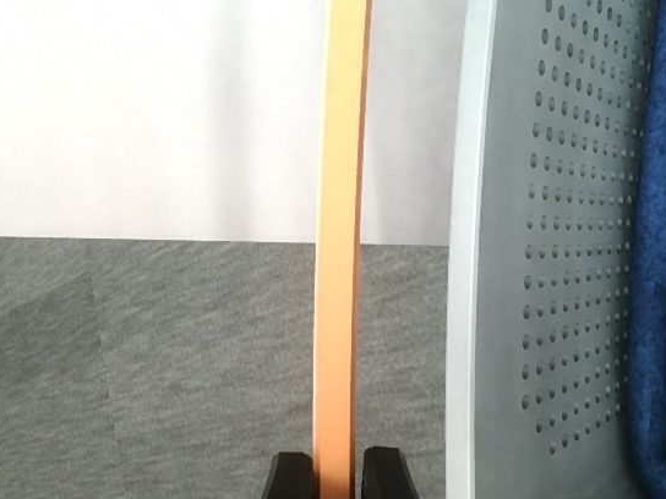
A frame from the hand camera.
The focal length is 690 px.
Prompt: Give the depth of pixel (6, 109) relative to the camera.
Response: 17.2 centimeters

Prompt: Farther one, pixel (108, 78) or pixel (127, 288)?
Response: pixel (127, 288)

Prompt: Which of these is closer to the viewer: pixel (372, 328) or pixel (459, 494)?
Response: pixel (459, 494)

Prompt: how far away is pixel (611, 108) from the camera in this shot
Response: 28.2 centimeters

Prompt: Quick one: depth of pixel (80, 142)?
Response: 18.5 centimeters

Prompt: Measure how far pixel (80, 142) and pixel (372, 328) are from each other.
Response: 122.3 centimeters

